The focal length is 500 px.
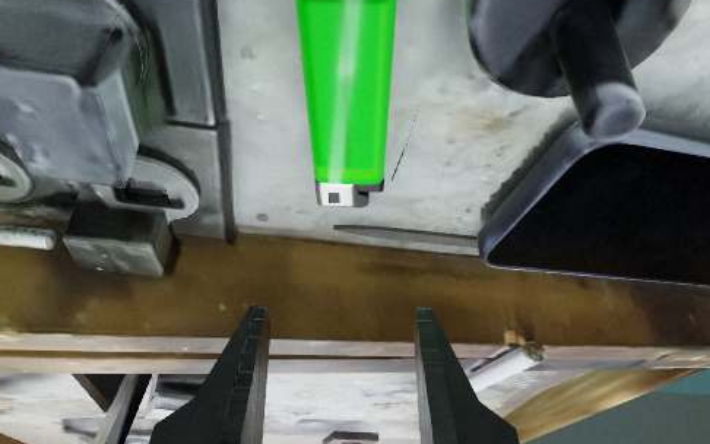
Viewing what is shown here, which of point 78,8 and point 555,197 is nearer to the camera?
point 78,8

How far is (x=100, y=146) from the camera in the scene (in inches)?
4.82

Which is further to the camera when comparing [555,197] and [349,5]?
[555,197]

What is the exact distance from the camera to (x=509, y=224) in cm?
16.7

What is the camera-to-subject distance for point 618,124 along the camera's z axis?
0.230 feet

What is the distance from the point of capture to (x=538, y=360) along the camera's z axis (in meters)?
0.18

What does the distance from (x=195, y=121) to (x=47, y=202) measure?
0.08m

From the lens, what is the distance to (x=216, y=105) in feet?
0.48

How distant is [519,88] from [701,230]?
0.13 meters

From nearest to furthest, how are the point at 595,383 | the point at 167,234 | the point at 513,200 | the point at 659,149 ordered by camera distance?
the point at 659,149 < the point at 513,200 < the point at 167,234 < the point at 595,383

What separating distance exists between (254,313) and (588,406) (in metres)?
0.67

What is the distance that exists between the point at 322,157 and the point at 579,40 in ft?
0.29

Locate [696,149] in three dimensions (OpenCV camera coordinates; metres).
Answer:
(0.095, -0.020, 0.140)

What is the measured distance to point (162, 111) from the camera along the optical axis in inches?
5.87

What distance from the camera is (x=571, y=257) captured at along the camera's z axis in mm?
189

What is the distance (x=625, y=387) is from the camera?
1.900 feet

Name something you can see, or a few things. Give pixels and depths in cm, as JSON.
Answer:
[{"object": "cigarette", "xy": [493, 370], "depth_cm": 20.6}]

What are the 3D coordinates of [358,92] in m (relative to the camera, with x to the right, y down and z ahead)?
(0.001, -0.033, 0.132)
